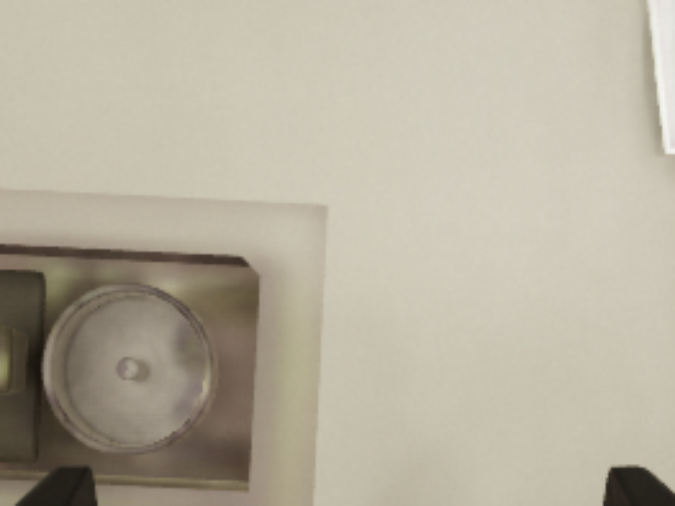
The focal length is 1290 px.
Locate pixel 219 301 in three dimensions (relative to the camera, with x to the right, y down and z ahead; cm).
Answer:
(-1.6, 0.7, 17.5)

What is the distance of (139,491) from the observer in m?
0.158

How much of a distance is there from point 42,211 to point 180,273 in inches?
0.90

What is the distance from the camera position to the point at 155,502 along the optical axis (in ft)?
0.518

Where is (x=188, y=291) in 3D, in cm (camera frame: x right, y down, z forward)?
(-2.0, 0.5, 17.5)

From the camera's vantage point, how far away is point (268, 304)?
161 millimetres

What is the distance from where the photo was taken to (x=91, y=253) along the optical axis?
167mm

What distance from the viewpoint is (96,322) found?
0.172m

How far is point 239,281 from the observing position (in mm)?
176

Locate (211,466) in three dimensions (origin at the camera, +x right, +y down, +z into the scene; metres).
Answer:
(-0.017, 0.029, 0.173)

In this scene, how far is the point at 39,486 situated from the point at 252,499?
0.060 metres

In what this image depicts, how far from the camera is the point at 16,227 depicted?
0.161m

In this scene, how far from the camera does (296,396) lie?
0.523 feet

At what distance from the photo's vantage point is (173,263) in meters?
0.176
